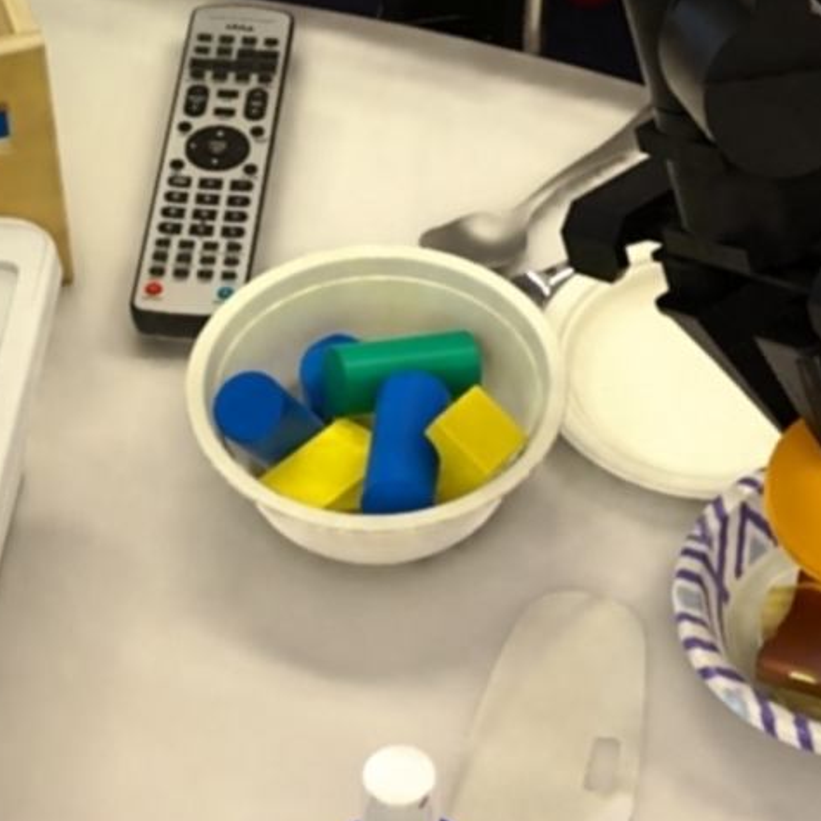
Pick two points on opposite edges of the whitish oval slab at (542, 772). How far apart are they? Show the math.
True span ≈ 6.8 cm
Edge pixels: (463, 753), (634, 795)
Span in the image = √((634 − 463)² + (795 − 753)²) = 176 px
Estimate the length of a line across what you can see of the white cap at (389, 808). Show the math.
True span ≈ 2.4 cm
Edge pixels: (359, 808), (438, 808)
Span in the image = 438 − 359 = 79 px
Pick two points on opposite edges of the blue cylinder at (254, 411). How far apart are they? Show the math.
True span ≈ 4.1 cm
Edge pixels: (222, 383), (297, 449)
Span in the image = √((297 − 222)² + (449 − 383)²) = 100 px
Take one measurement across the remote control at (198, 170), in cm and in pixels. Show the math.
True span ≈ 5.0 cm
Edge pixels: (160, 162), (267, 185)
Span in the image = √((267 − 160)² + (185 − 162)²) = 109 px
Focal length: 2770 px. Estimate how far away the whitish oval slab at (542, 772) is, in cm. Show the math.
Distance from the camera = focal length × true span / span in the image = 2770 × 6.8 / 176 = 107.0 cm
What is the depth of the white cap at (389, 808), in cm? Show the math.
Distance from the camera = focal length × true span / span in the image = 2770 × 2.4 / 79 = 84.2 cm
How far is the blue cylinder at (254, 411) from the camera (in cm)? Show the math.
Distance from the camera = focal length × true span / span in the image = 2770 × 4.1 / 100 = 113.6 cm
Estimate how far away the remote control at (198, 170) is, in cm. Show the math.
Distance from the camera = focal length × true span / span in the image = 2770 × 5.0 / 109 = 127.1 cm
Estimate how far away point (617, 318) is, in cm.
123.7
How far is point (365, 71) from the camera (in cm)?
134.2
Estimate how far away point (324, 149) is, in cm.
130.2
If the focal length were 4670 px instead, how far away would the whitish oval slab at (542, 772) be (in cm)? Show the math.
Distance from the camera = focal length × true span / span in the image = 4670 × 6.8 / 176 = 180.4 cm
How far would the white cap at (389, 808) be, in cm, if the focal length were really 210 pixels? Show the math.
Distance from the camera = focal length × true span / span in the image = 210 × 2.4 / 79 = 6.4 cm
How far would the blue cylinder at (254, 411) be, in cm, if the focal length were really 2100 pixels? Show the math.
Distance from the camera = focal length × true span / span in the image = 2100 × 4.1 / 100 = 86.1 cm
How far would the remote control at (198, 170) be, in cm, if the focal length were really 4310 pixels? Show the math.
Distance from the camera = focal length × true span / span in the image = 4310 × 5.0 / 109 = 197.7 cm
